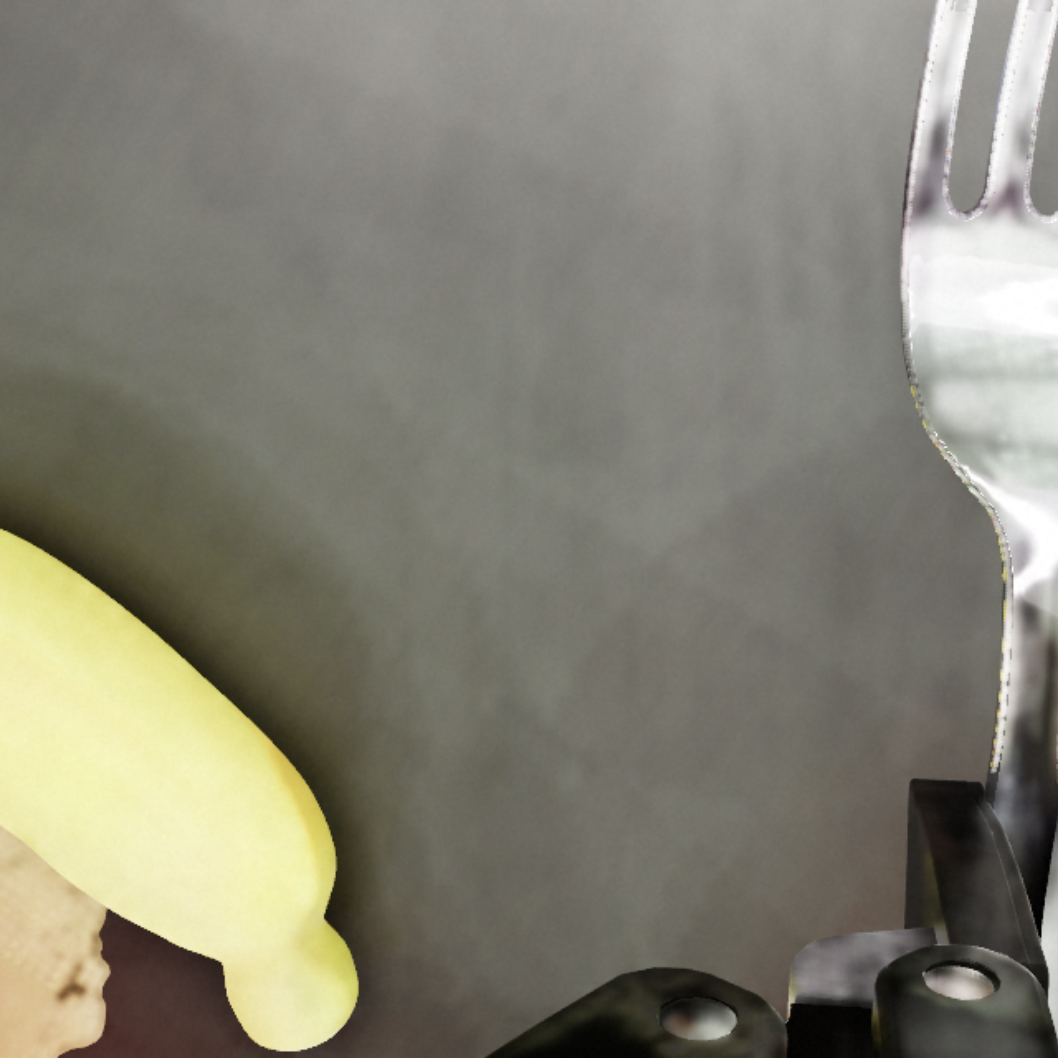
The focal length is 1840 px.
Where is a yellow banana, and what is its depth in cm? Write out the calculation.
Location: (194, 792)
Edge pixels: (52, 865), (201, 675)
Span in the image = √((201 - 52)² + (865 - 675)²) = 241 px
Real span ≈ 2.8 cm
Depth = focal length × real span / span in the image = 1840 × 2.8 / 241 = 21.4 cm
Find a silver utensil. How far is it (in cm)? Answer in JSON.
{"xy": [1043, 395], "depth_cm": 16.1}
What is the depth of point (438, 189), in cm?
22.1
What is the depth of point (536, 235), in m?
0.22
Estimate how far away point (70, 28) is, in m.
0.21
